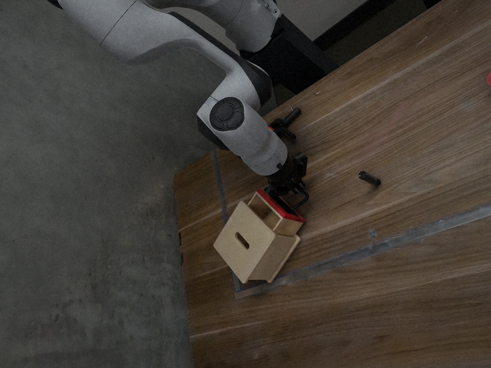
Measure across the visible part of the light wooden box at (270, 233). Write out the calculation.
Physical size ≈ 18.2 cm
Endpoints: (235, 209), (294, 249)
Size in pixels = √((294 − 235)² + (249 − 209)²) = 71 px
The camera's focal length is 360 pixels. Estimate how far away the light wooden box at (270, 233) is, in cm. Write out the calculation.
Depth = focal length × physical size ÷ size in pixels = 360 × 18.2 ÷ 71 = 92.3 cm
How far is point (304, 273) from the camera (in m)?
0.89
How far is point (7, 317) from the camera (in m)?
0.79
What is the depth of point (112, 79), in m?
1.30
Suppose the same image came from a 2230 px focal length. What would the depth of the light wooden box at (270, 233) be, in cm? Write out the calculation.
Depth = focal length × physical size ÷ size in pixels = 2230 × 18.2 ÷ 71 = 571.6 cm
